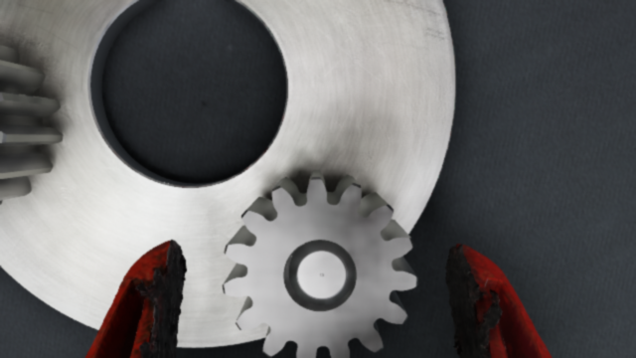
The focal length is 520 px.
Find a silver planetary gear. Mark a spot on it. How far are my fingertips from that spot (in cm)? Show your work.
Where the fingertips would meet: at (320, 263), depth ≈ 11.3 cm
Silver planetary gear: at (341, 320), depth ≈ 11.3 cm
Ahead = object depth − fingertip depth = 11.3 − 11.3 = 0.0 cm
Right of the fingertips ≈ 0.4 cm
Down from the fingertips ≈ 1.2 cm
Total distance = √(ahead² + right² + down²) = √(0.0² + 0.4² + 1.2²) = 1.3 cm
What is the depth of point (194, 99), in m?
0.142
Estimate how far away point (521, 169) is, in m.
0.144
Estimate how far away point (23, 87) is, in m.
0.128
